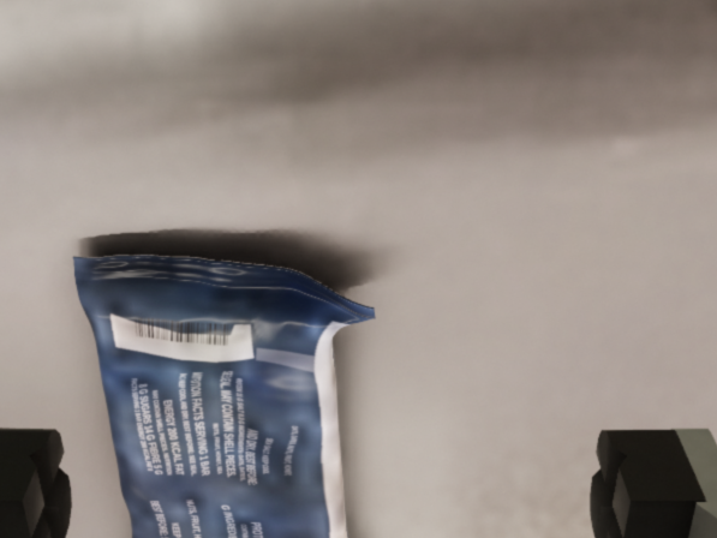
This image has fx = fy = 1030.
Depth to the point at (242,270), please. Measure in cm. 22.1 cm, roughly.
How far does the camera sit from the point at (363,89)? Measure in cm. About 21.2 cm from the camera.
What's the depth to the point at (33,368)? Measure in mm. Its depth is about 249 mm.
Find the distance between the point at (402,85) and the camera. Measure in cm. It's roughly 21.1 cm from the lens.
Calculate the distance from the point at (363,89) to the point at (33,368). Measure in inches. 4.2 in
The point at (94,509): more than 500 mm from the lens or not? No.
